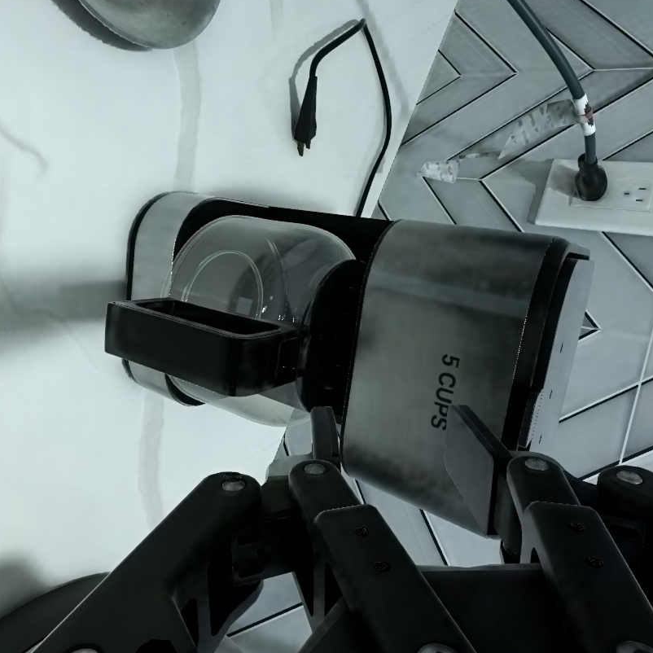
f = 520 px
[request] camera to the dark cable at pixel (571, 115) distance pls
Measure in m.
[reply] About 0.445 m.
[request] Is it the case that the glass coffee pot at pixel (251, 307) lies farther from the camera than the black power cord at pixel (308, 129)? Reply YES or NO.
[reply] NO
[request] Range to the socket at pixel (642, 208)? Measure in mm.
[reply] Close to 493 mm.
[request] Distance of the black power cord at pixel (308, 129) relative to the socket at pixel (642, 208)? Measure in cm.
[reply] ~31.6 cm
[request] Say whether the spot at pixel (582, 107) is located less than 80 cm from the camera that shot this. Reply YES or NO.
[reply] YES
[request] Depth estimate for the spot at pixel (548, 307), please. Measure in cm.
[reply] It's roughly 20.6 cm from the lens.
